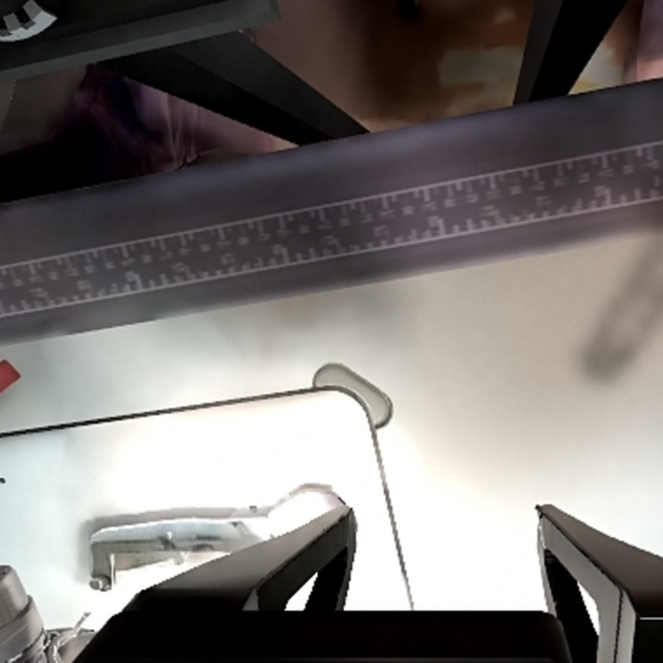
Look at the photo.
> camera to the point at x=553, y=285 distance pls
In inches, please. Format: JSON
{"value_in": 8.9}
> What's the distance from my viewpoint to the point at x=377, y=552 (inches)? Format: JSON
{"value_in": 11.1}
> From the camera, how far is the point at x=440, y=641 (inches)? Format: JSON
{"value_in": 2.6}
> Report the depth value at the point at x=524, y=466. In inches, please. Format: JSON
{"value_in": 9.8}
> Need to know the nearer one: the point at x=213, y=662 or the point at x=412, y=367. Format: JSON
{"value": "point at x=213, y=662"}
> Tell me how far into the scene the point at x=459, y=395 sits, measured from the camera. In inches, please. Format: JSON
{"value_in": 9.9}
